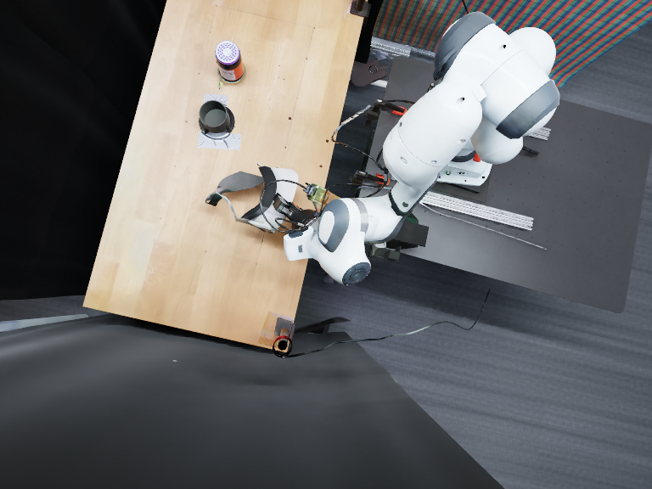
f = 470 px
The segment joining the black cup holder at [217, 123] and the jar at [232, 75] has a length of 0.14 metres.
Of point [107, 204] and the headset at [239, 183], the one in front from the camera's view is the headset at [239, 183].
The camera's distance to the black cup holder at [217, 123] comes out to 1.40 metres.
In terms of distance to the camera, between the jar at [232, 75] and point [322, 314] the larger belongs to point [322, 314].
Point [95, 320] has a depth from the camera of 1.59 metres.
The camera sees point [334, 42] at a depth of 1.45 metres.
